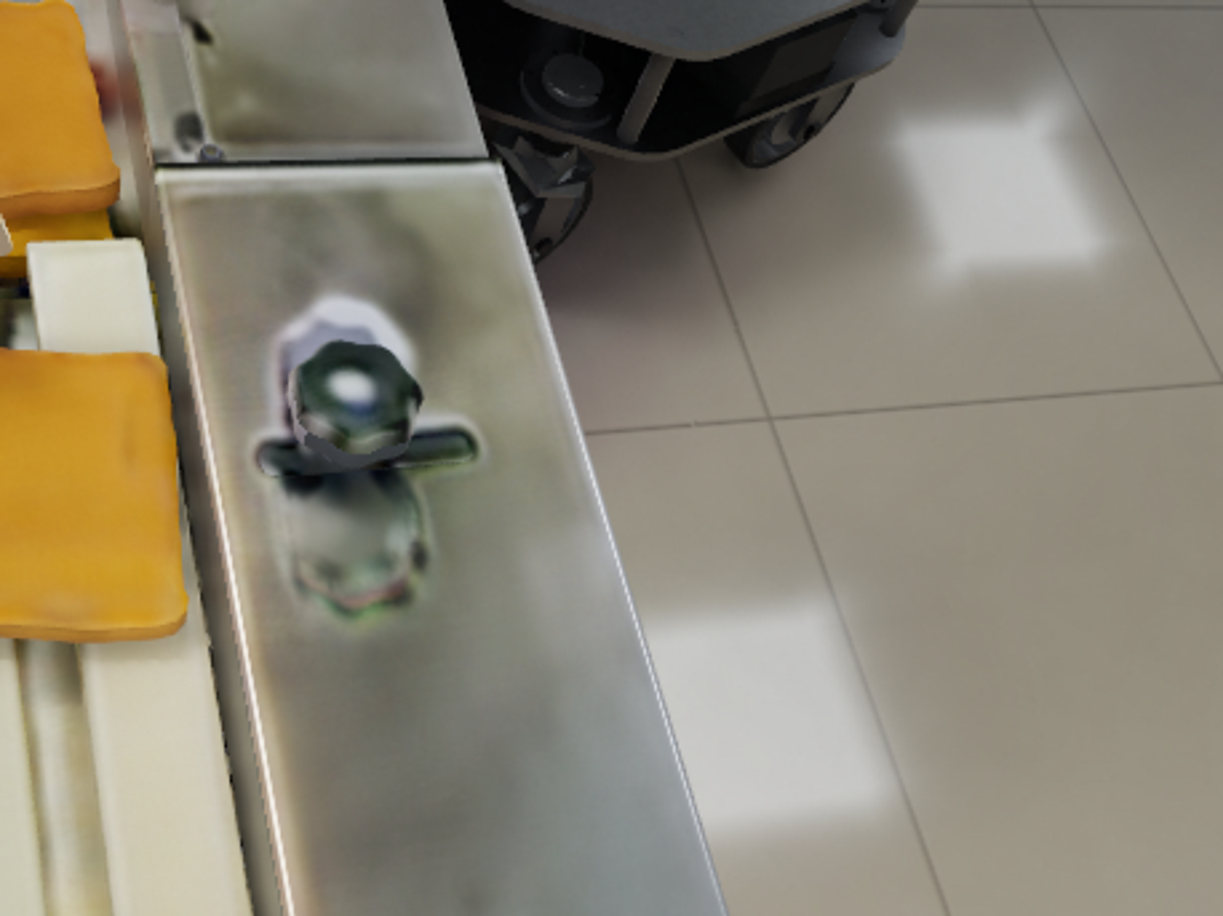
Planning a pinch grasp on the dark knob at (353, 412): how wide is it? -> 3.7cm.
